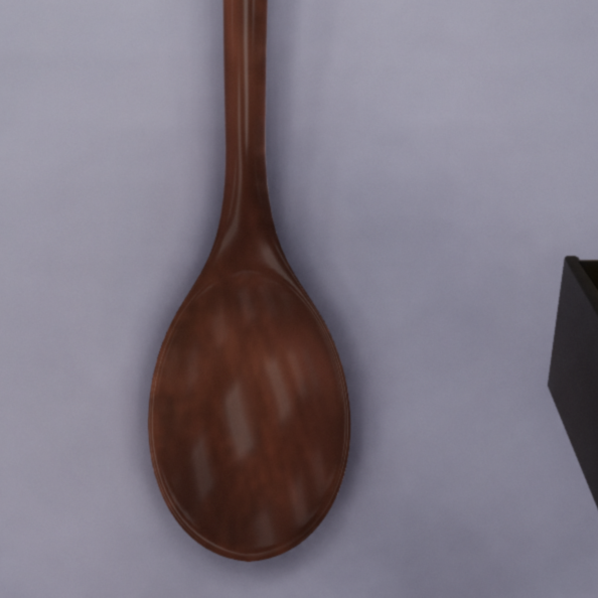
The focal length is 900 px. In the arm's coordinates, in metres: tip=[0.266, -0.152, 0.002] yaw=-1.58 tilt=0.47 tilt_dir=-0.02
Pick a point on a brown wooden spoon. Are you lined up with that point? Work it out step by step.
Brown wooden spoon: pixel (264, 439)
Going straight down, the gripper lands at: (255, 263)
Error right in the picture ≈ 0.001 m
Error up in the picture ≈ -0.039 m
Picture right, in the arm's axes = (cos(yaw), sin(yaw)) = (cos(-1.58), sin(-1.58)) = (-0.009, -1.000)
Picture up, in the arm's axes = (-sin(yaw), cos(yaw)) = (1.000, -0.009)
Move = error right * picture right + error up * picture up = 0.001 * (-0.009, -1.000) + (-0.039) * (1.000, -0.009) = (-0.039, -0.001) m
Goal = tip + move = (0.266, -0.152) + (-0.039, -0.001) = (0.227, -0.153) m
Distance to move = sqrt((-0.039)^2 + (-0.001)^2) = 0.039 m
Lined up (within 0.02 m)? 0.039 >= 0.02, so no
